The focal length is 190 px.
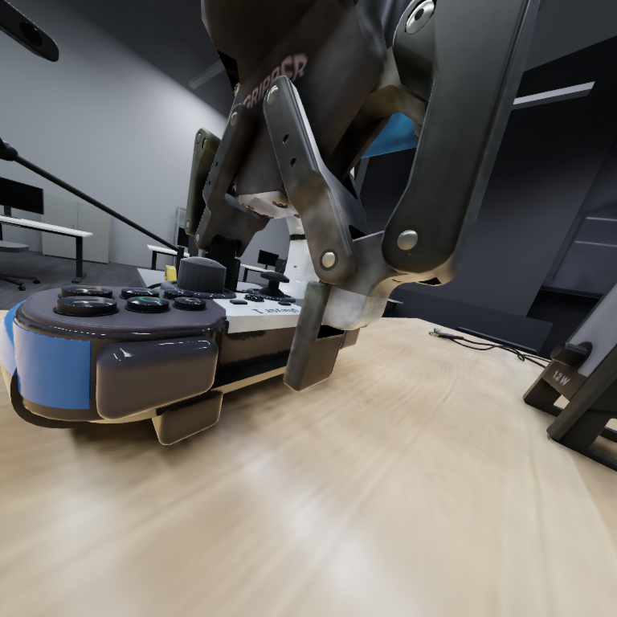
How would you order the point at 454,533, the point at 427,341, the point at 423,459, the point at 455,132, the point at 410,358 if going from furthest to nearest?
the point at 427,341 → the point at 410,358 → the point at 423,459 → the point at 454,533 → the point at 455,132

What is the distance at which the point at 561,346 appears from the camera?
5.00 inches

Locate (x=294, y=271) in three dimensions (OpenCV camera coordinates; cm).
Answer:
(-3.7, -9.7, 49.9)

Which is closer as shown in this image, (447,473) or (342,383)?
(447,473)

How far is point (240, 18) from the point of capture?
2.49 inches

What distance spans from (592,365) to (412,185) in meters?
0.171

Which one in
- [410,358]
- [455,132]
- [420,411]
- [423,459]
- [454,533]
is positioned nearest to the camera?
[455,132]

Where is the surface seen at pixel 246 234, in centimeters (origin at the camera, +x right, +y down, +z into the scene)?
(-3.7, -4.4, 11.3)

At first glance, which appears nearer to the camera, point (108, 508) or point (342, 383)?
point (108, 508)

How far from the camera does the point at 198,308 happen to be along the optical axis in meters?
0.064

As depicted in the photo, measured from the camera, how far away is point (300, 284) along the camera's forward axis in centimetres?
50.0

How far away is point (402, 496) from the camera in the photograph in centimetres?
6.1

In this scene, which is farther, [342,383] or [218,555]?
[342,383]

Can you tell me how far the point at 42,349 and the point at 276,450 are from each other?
6.5cm

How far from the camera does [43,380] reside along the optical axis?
39 mm

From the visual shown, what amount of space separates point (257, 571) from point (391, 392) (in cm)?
10.5

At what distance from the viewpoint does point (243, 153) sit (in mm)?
80

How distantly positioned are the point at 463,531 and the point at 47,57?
66.2 centimetres

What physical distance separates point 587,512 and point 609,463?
2.37 inches

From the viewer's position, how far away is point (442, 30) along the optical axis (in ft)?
0.115

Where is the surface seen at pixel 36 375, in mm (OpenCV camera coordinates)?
(-56, 14, 39)

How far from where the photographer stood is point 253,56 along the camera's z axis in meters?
0.073

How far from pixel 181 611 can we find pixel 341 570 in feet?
0.104
